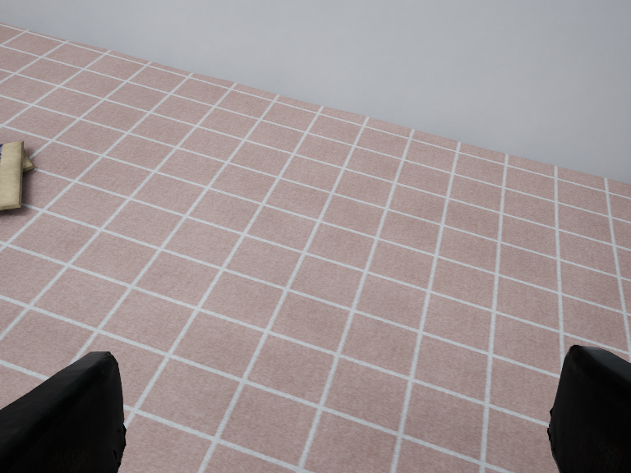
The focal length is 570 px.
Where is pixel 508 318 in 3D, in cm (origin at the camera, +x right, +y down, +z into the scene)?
(13.4, 5.7, 39.6)

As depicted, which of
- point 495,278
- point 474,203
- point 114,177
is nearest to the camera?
point 495,278

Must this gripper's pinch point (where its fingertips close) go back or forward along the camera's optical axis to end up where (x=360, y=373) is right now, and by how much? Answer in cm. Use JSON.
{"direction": "forward", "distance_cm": 23.1}

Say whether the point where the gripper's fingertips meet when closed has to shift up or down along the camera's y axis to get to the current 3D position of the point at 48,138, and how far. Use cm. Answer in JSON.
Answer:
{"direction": "up", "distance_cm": 11.4}

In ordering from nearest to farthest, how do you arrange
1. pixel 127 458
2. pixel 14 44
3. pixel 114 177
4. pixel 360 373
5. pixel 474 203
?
pixel 127 458, pixel 360 373, pixel 114 177, pixel 474 203, pixel 14 44

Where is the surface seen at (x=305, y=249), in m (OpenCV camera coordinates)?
(-0.008, 0.009, 0.420)

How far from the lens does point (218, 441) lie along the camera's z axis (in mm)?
303

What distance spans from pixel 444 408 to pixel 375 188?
208 mm

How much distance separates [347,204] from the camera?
0.465 meters

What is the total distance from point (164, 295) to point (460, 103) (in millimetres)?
331

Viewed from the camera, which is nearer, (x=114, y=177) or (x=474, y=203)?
(x=114, y=177)

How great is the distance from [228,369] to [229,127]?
261 millimetres

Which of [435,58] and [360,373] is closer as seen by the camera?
[360,373]

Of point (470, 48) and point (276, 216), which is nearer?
point (276, 216)

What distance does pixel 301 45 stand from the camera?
543mm

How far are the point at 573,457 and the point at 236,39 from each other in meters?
0.524

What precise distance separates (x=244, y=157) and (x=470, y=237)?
202 millimetres

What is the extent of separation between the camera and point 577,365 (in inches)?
4.12

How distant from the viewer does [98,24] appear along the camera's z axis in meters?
0.587

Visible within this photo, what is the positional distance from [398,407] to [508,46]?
13.05 inches

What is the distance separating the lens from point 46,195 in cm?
42.6

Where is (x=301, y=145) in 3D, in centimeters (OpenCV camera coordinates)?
(-1.3, -8.3, 51.9)

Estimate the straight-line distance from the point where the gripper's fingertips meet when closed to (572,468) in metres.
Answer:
0.045

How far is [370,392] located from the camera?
337 millimetres

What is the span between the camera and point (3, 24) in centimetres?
61.2

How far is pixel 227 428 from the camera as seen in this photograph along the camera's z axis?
30.9cm

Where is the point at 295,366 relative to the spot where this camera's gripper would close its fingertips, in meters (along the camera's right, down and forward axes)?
(-0.017, 0.047, 0.228)
